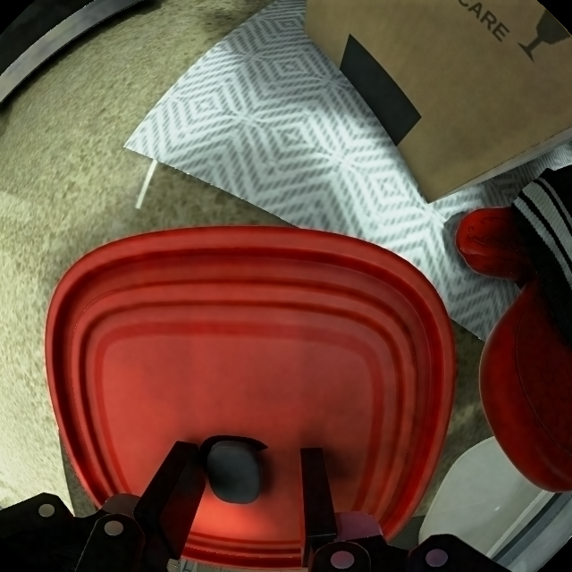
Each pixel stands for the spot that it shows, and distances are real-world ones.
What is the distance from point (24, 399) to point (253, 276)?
25.0 centimetres

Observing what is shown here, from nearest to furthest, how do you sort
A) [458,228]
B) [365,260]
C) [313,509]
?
1. [313,509]
2. [365,260]
3. [458,228]

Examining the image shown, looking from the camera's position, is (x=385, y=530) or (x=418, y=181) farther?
(x=418, y=181)

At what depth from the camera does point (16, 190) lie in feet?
0.46

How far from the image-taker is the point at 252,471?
71 millimetres

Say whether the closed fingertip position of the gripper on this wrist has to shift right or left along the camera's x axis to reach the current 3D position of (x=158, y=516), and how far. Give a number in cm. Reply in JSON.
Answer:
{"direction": "left", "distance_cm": 1.8}

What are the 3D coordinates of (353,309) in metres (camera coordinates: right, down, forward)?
(0.019, 0.007, 0.074)

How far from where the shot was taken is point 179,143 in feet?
0.47

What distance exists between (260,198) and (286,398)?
0.11 m

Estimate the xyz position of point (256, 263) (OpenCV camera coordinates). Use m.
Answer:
(-0.009, -0.007, 0.076)

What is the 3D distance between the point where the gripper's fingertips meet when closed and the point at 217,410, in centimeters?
2.5

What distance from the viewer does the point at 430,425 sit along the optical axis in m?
0.08

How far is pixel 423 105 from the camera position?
0.10 metres

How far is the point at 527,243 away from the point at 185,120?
0.24 m

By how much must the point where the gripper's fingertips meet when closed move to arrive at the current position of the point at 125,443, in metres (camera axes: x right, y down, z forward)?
(-0.051, -0.001, 0.001)

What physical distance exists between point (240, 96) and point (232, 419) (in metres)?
0.19

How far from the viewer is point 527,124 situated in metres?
0.05

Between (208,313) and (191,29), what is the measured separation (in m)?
0.27

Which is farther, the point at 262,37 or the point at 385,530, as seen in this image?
the point at 262,37

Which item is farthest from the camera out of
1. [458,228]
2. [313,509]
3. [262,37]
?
[262,37]

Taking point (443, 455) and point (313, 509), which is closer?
point (313, 509)

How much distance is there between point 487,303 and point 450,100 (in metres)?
0.13

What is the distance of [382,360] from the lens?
7.6cm

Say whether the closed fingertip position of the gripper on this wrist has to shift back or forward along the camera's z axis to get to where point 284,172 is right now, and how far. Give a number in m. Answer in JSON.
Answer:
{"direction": "forward", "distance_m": 0.067}

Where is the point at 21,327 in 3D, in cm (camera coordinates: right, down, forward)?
(-22.0, 3.4, 13.6)

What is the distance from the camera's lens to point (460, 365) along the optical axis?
0.465ft

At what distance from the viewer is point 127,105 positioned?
0.482ft
